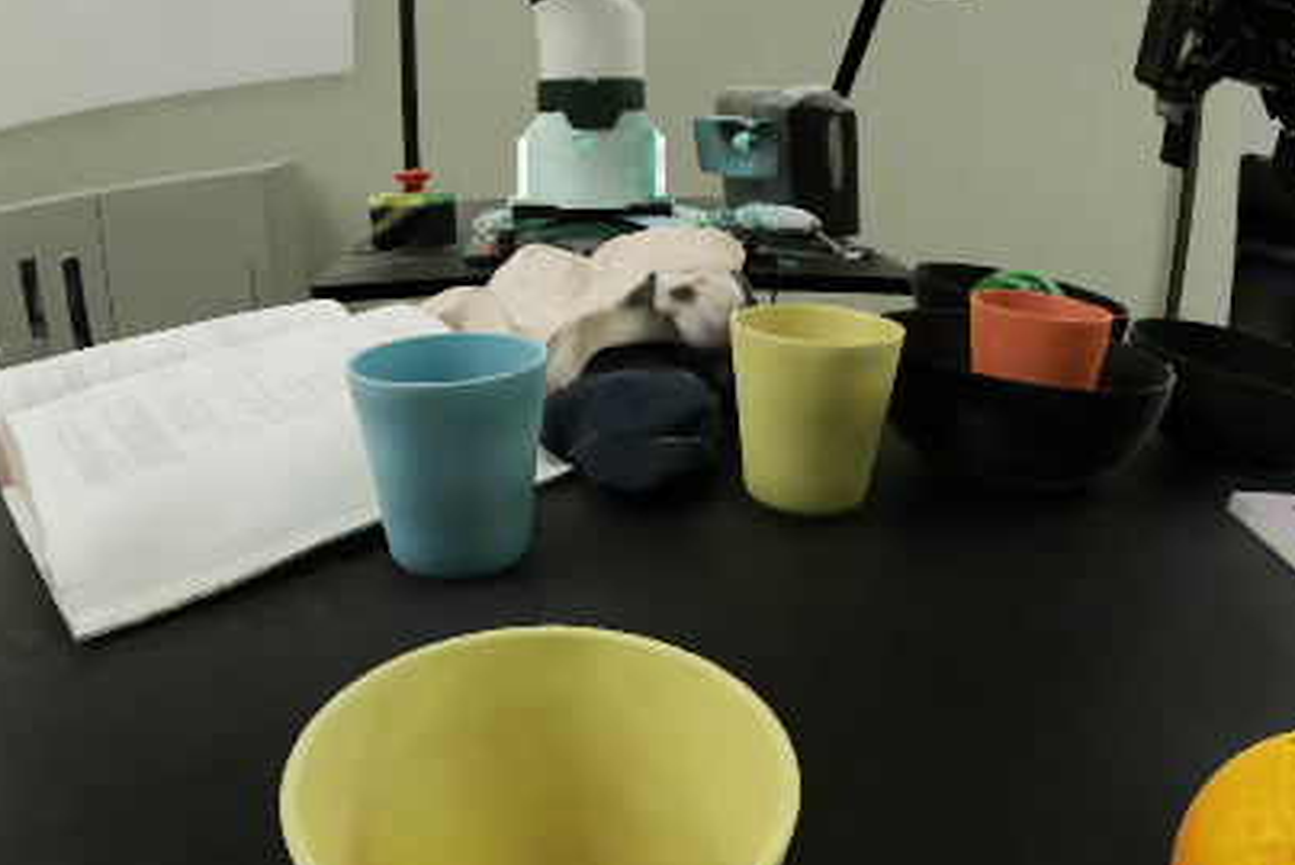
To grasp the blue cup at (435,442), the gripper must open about 0.06 m.
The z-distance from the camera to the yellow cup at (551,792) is 0.18 m.
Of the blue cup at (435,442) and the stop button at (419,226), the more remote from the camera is the stop button.
